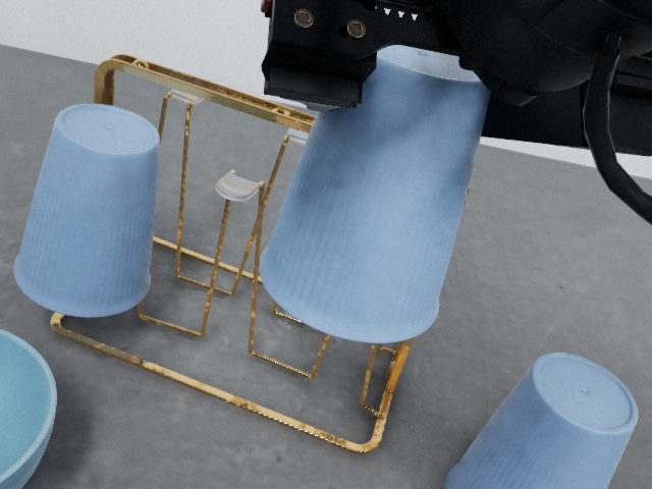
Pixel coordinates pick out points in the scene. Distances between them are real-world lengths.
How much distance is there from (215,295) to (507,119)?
0.318 metres

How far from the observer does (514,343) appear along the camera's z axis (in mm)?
555

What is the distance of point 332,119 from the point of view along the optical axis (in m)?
0.255

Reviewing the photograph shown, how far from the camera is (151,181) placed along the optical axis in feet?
1.303

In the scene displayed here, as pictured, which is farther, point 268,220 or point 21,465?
point 268,220

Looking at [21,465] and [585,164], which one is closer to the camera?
[21,465]

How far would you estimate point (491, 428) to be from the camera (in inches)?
14.99

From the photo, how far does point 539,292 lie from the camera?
625mm

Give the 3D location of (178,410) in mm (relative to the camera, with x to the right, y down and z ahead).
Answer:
(-91, 102, 425)

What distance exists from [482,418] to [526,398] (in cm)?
12.9

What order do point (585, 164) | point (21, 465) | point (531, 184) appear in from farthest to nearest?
point (585, 164)
point (531, 184)
point (21, 465)

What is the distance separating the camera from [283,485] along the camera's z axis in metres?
0.397

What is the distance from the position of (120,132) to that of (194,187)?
254 millimetres

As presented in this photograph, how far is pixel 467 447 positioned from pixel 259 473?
14.2 centimetres

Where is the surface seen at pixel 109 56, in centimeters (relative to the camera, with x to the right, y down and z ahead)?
(-25.8, -22.4, 81.9)

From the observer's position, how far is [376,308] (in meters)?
0.273

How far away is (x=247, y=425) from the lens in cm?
42.7
